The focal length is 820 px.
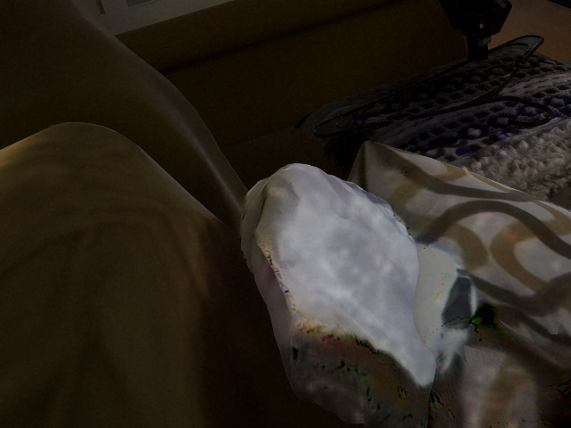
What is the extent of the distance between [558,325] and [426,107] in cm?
61.2

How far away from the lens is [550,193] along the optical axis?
98.0 cm

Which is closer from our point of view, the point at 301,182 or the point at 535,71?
the point at 301,182

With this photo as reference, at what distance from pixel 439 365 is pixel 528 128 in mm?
577

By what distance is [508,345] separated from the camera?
1.986 ft

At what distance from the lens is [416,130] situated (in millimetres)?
1139

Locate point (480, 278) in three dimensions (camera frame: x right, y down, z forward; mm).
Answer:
(156, 52, 657)

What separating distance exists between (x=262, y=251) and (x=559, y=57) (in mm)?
2401

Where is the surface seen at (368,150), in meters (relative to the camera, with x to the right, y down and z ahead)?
(0.087, -0.067, 0.859)

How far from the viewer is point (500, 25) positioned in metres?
1.177

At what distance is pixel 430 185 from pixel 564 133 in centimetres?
33.9

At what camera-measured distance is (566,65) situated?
49.65 inches

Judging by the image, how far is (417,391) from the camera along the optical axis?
55.7 cm

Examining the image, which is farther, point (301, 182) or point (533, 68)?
point (533, 68)

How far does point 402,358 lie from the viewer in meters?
0.563

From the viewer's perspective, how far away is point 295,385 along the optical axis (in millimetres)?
518

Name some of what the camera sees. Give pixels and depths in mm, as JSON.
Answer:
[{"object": "dark clothes hanger", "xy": [322, 127], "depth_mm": 1124}, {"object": "white cloth", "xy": [335, 246], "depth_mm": 646}]

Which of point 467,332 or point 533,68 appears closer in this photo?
point 467,332
